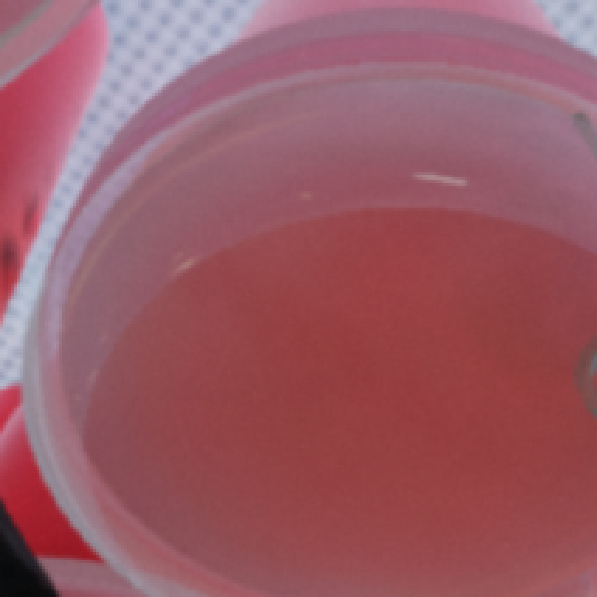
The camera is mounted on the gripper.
Quick sanity check: the pink cup located at (525,432) more than 48 millimetres out from the camera? -> yes
Give the depth of the spot at pixel (38,488) relative to the camera. In millimetres, please. Just the number. -> 184
Determine whether the spot at pixel (68,114) is positioned at a distance of less than 100 millimetres from the camera. -> no
Tell me whether the spot at pixel (18,147) is closer to the camera than the spot at pixel (316,4). -> no
